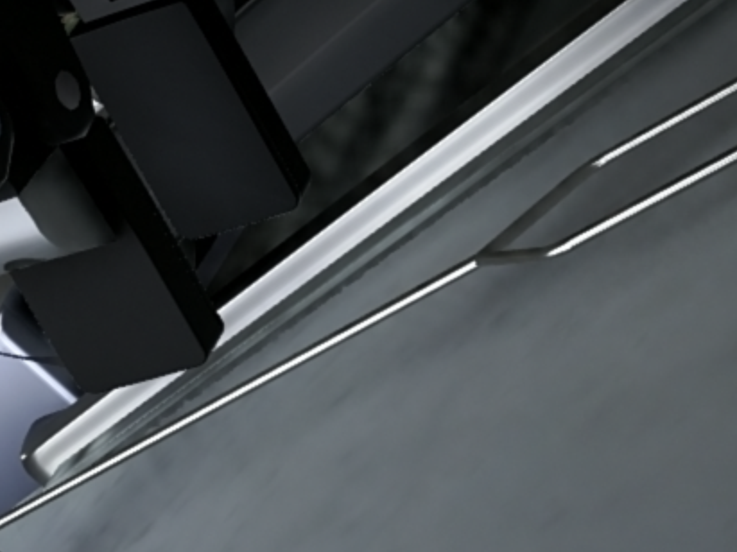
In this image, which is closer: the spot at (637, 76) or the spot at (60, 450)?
the spot at (637, 76)
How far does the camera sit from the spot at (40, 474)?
around 48.0 cm
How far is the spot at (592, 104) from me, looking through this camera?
around 38.6 cm
